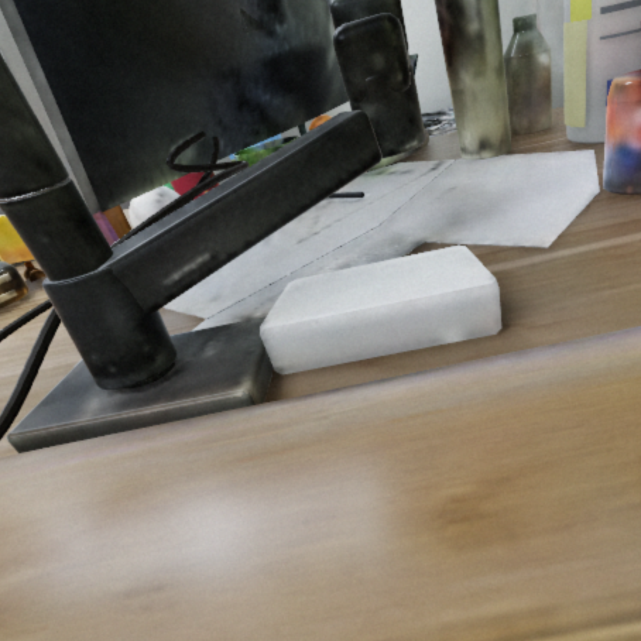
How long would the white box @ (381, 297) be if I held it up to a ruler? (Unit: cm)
Around 15 cm
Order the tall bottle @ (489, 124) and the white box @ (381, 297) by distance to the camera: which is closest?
The white box
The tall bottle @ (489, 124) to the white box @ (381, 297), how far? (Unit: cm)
Around 43 cm
